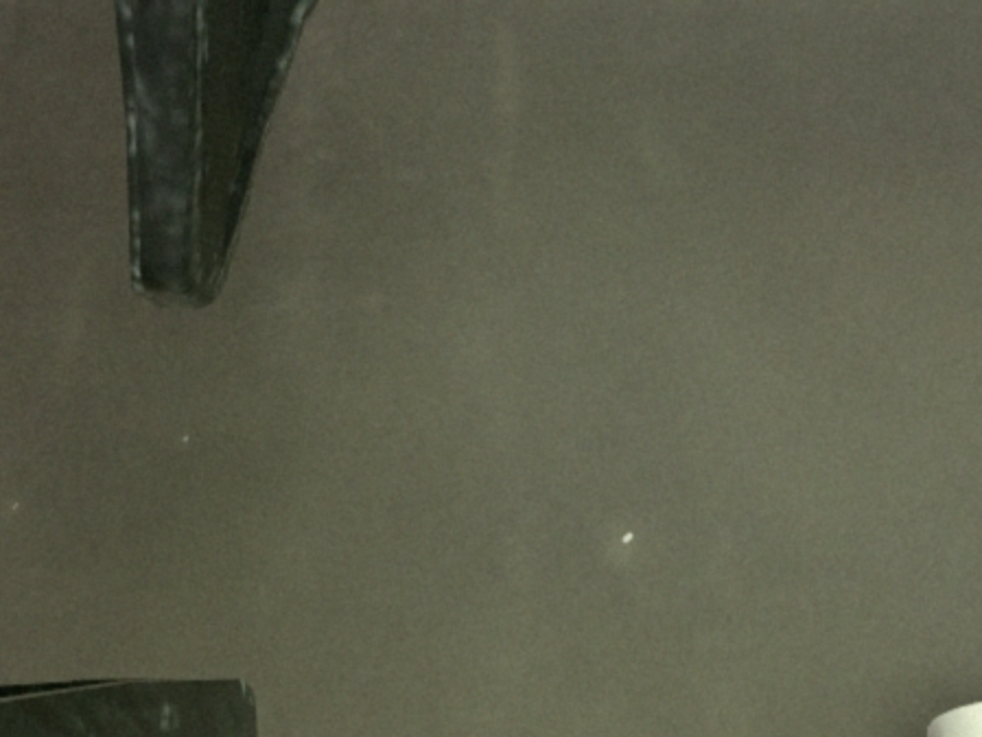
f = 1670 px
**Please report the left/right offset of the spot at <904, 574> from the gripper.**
right 1.5 inches

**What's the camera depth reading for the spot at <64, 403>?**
9.4 inches

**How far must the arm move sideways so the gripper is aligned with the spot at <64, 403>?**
left 3.2 inches

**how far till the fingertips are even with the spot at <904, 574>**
4.1 inches

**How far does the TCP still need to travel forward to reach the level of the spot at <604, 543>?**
4.2 inches

